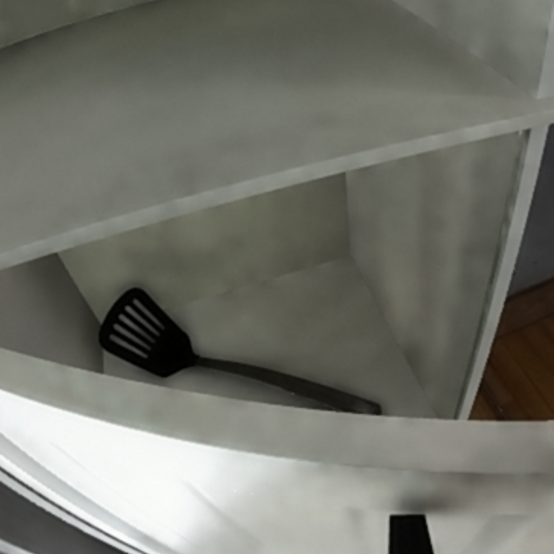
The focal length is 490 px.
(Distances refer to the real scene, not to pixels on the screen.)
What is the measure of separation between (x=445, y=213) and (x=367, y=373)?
0.839 feet

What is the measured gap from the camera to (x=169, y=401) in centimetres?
13.0

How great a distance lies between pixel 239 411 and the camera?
0.411 feet

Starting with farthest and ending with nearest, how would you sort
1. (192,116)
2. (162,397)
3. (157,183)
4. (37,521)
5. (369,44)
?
(37,521)
(369,44)
(192,116)
(157,183)
(162,397)

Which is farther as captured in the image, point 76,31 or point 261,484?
point 76,31

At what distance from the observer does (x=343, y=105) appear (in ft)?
0.65

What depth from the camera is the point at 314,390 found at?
19.58 inches

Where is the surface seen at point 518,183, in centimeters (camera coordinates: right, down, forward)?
(11.8, -4.5, 21.8)

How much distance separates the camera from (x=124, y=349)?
54.8cm

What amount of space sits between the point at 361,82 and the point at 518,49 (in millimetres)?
74

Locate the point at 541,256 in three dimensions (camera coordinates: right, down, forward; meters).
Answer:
(0.700, -0.045, 1.183)

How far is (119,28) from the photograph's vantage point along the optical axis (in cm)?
32.4

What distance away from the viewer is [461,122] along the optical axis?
17.8 cm

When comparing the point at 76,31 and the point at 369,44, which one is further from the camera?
the point at 76,31

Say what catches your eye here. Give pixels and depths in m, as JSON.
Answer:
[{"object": "white cabinet door", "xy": [189, 509], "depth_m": 0.231}]

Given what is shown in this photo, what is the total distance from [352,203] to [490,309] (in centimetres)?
29.2

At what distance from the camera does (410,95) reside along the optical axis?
197 millimetres

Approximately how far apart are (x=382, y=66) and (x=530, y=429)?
0.18 m
